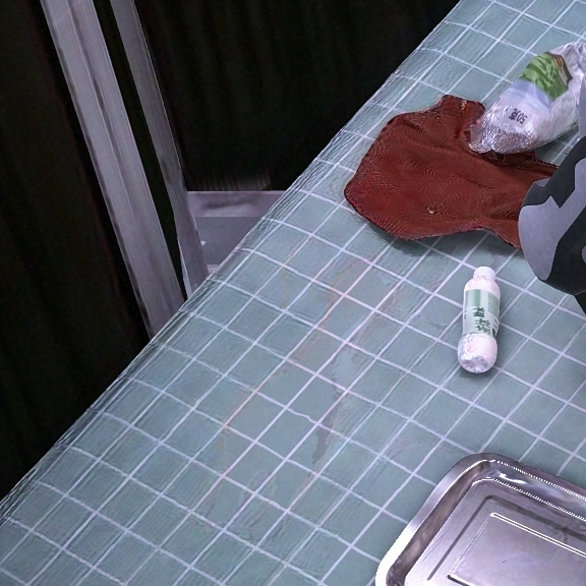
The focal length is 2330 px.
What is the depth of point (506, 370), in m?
2.237
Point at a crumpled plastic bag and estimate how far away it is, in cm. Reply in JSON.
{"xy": [555, 109], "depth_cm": 240.3}
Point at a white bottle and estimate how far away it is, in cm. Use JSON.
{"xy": [482, 300], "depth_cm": 225.2}
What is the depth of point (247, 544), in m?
2.132
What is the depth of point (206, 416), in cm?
223.5
